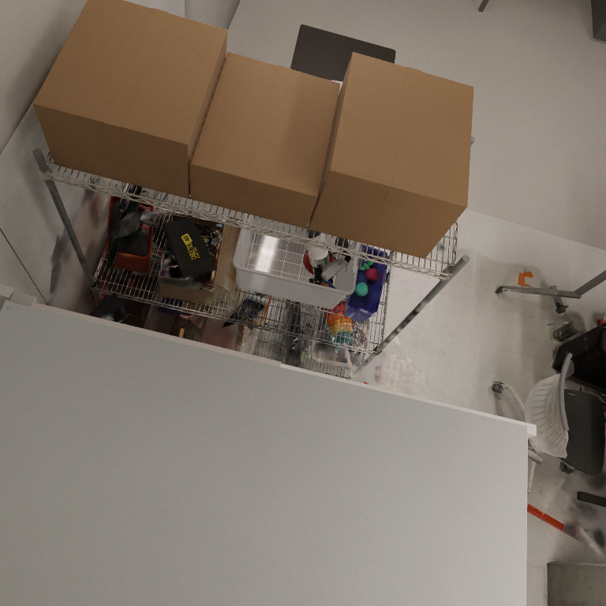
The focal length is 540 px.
dist the black box at (178,235) to the carton at (246,162)	0.77m.
range offset the black box at (178,235) behind pixel (87,123)	0.79m.
Euclidean distance pixel (87,123) to pixel (396,71)	0.92m.
pixel (212,141) camera distance	1.60m.
pixel (156,118) distance from pixel (413,77)	0.79m.
depth separation pixel (45,112) to pixel (194,271)	0.77m.
the carton at (246,162) depth (from camera)	1.59m.
